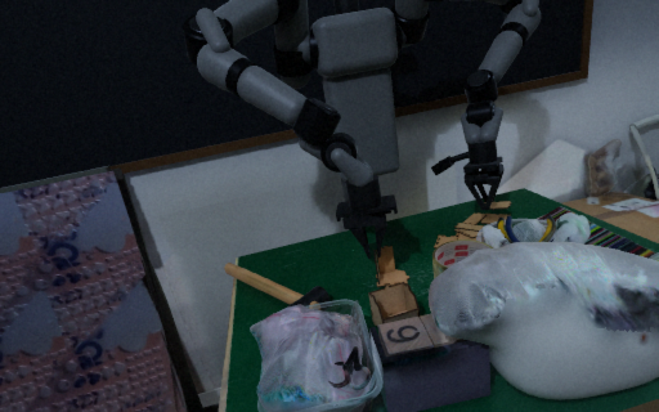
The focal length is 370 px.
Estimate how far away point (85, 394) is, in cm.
123.0
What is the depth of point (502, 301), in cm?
35.7
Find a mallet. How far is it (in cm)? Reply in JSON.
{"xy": [277, 291], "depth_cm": 67.5}
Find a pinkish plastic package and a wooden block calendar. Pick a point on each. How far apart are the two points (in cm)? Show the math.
Pinkish plastic package: at (299, 336), depth ≈ 44.8 cm
Wooden block calendar: at (445, 363), depth ≈ 41.5 cm
Difference in the image plane ≈ 16.6 cm
Depth difference = 44.8 - 41.5 = 3.3 cm
Straight-line distance = √(difference in the image plane² + depth difference²) = √(16.6² + 3.3²) = 16.9 cm
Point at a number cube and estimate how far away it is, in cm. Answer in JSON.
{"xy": [409, 335], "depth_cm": 43.8}
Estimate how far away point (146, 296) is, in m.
1.25
